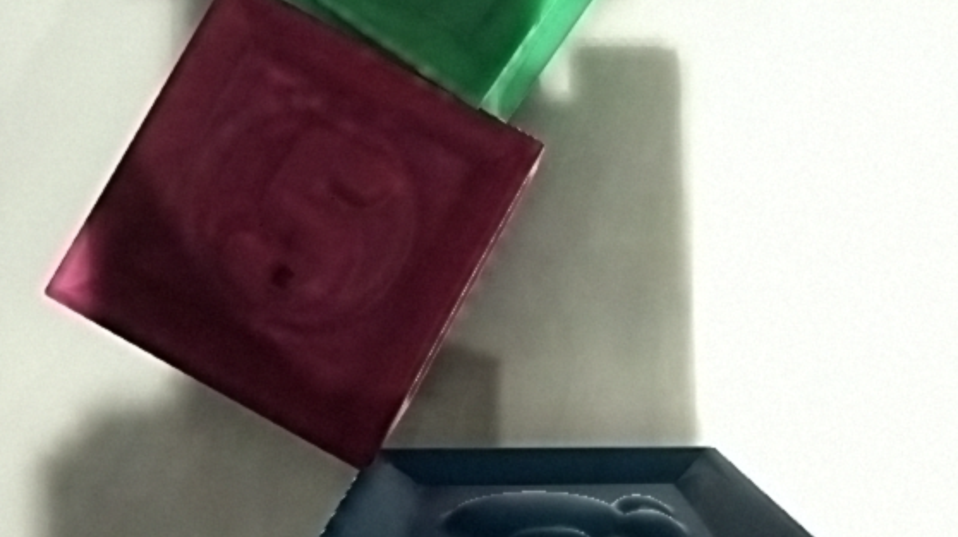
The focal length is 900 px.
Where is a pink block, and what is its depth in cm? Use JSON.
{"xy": [217, 254], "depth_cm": 13.4}
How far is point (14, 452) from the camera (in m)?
0.181
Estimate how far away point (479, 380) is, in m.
0.182
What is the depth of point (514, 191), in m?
0.132
